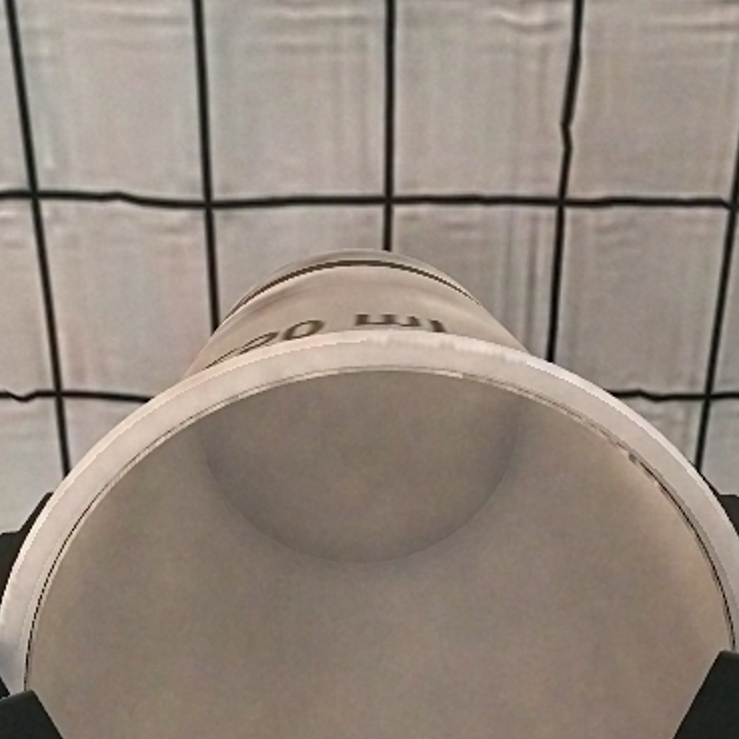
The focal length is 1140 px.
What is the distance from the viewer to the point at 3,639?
0.108m

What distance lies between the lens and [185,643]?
154 mm

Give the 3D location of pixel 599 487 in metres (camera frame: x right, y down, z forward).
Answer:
(0.030, 0.015, 0.146)

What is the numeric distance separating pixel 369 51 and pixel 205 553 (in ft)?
0.356

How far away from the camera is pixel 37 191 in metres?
0.241

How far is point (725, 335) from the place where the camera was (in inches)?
10.11

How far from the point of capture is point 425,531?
7.57 inches

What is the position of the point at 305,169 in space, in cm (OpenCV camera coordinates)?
(-1.3, -4.2, 23.6)

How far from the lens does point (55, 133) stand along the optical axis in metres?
0.235

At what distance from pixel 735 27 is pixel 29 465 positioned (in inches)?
7.30

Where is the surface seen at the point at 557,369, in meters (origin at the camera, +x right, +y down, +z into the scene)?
(0.017, 0.000, 0.101)

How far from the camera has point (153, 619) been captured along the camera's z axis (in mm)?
150

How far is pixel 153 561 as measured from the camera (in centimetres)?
15.5

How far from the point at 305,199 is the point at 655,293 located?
0.081 meters

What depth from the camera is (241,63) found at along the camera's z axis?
0.736ft

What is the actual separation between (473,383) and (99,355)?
0.106 metres

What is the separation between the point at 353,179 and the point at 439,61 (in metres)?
0.030
